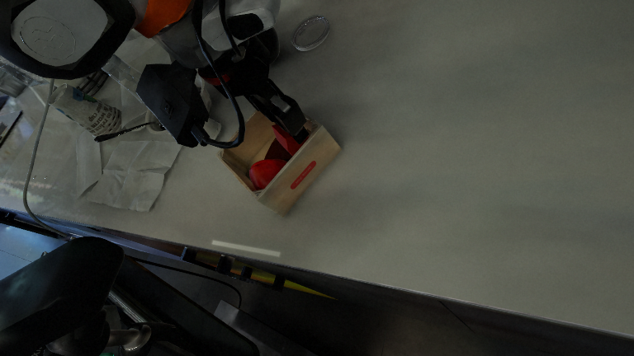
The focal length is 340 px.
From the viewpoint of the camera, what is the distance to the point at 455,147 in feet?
1.38

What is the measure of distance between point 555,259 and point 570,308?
1.71 inches

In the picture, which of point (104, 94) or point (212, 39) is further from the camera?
point (104, 94)

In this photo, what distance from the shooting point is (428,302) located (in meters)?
0.54

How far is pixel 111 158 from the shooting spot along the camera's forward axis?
0.79 m

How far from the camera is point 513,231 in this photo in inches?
13.74

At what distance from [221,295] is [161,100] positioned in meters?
1.39

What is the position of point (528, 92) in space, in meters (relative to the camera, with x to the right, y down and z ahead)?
(0.254, -0.102, 0.407)

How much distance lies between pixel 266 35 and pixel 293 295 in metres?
1.07

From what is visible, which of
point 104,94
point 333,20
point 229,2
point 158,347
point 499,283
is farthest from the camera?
point 104,94

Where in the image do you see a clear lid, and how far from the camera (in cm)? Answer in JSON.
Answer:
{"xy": [303, 43], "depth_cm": 64.3}

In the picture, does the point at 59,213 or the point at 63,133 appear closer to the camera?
the point at 59,213

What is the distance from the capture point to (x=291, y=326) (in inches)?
52.42

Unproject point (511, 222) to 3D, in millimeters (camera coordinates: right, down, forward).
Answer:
(202, 47, 354)

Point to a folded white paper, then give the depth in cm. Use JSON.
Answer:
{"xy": [86, 150], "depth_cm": 86.3}

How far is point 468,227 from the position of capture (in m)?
0.37

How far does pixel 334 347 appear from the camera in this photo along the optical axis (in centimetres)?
122.2

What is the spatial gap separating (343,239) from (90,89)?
96.3cm

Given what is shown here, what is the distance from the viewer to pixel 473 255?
35.6cm

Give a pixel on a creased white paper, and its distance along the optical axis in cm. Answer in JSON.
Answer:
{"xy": [145, 166], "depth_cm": 70.2}
